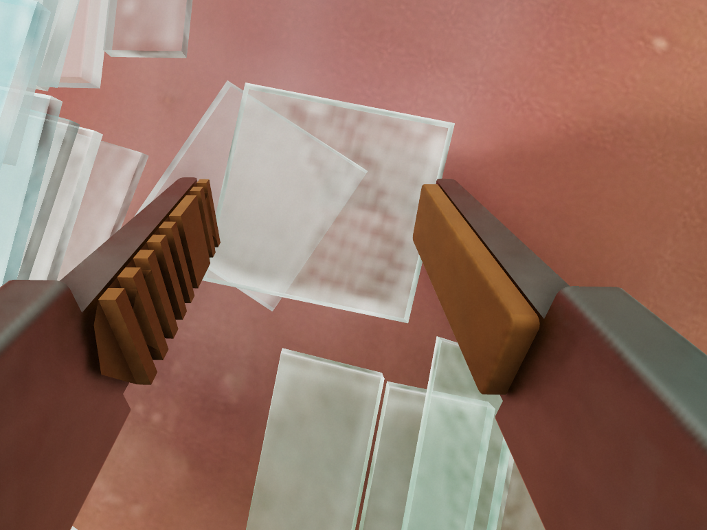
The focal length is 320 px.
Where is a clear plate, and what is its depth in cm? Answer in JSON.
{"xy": [47, 197], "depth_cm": 8.8}
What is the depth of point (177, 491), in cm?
9.8
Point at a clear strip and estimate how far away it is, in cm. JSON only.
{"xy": [154, 7], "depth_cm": 9.6}
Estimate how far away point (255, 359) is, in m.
0.098
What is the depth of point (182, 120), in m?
0.100
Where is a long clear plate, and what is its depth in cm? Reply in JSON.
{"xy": [308, 405], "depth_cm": 9.3}
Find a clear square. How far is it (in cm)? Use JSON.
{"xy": [345, 238], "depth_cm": 7.6}
